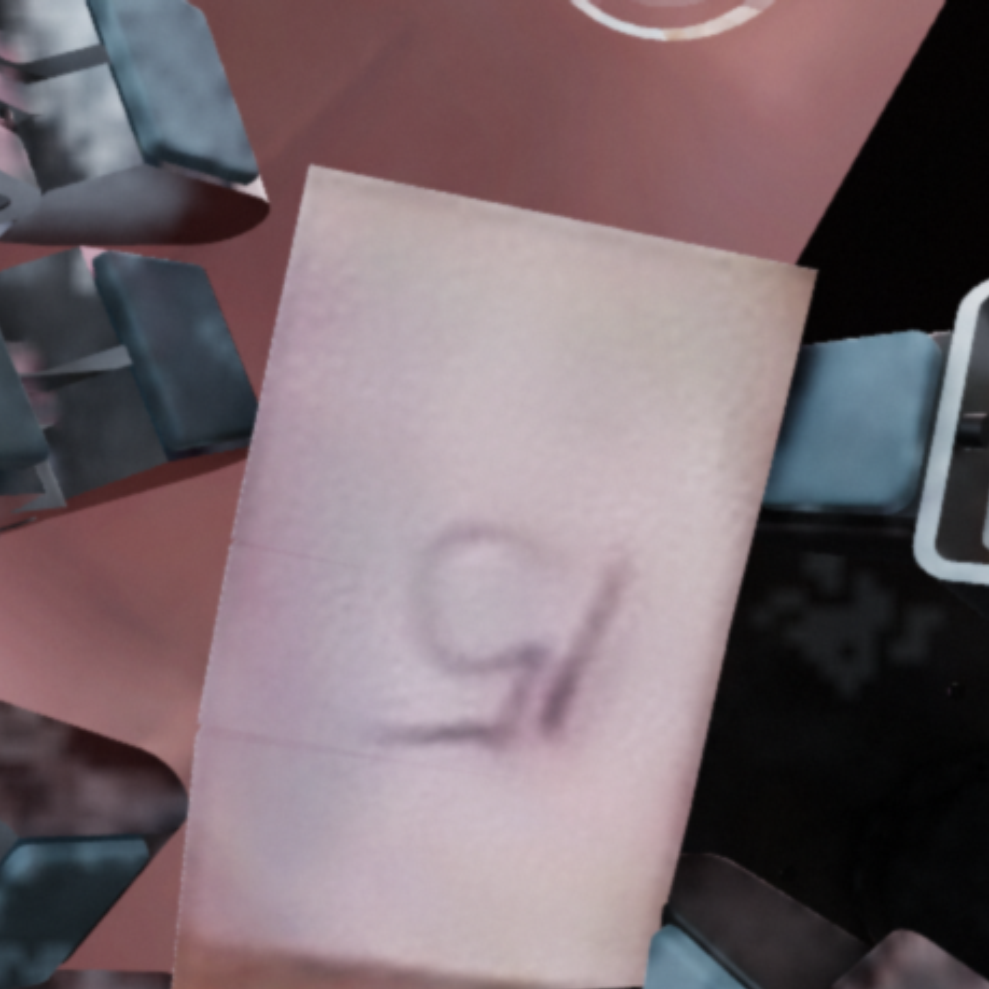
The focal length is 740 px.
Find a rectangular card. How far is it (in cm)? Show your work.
Location: (533, 447)
Edges: (222, 586), (716, 689)
Size in the image = √((716 − 222)² + (689 − 586)²) = 505 px
Real size ≈ 6.3 cm
Depth = focal length × real size ÷ size in the image = 740 × 6.3 ÷ 505 = 9.2 cm
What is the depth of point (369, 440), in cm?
8.9
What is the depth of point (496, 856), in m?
0.098
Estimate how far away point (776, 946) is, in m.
0.093
